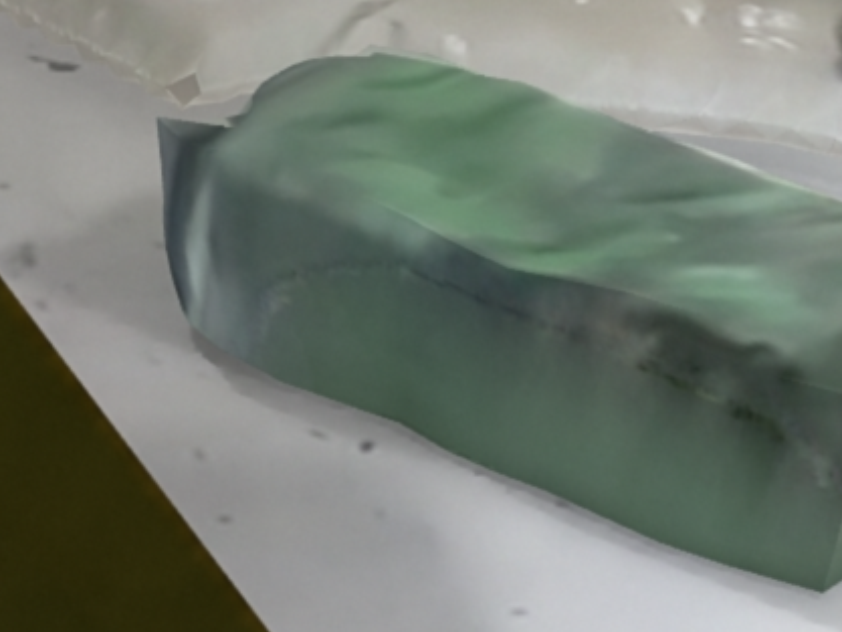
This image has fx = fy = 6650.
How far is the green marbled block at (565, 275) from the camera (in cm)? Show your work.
Real size ≈ 3.4 cm
Opposite edges: (497, 472), (619, 121)
Apparent size = √((619 − 497)² + (472 − 121)²) = 372 px
Depth = focal length × real size / apparent size = 6650 × 3.4 / 372 = 60.8 cm
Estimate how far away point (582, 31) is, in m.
0.631
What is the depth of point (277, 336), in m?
0.592
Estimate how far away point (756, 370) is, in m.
0.565
